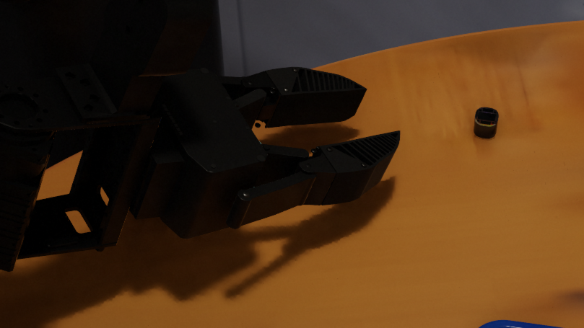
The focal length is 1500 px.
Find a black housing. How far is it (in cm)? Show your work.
Position in the image: (482, 125)
Edge pixels: (483, 138), (488, 107)
Apparent span = √((488 − 483)² + (138 − 107)²) = 31 px
Actual span ≈ 2.0 cm
Depth = focal length × actual span ÷ apparent span = 1500 × 2.0 ÷ 31 = 96.8 cm
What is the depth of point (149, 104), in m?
0.773
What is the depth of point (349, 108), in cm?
92.6
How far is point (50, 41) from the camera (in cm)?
96.0
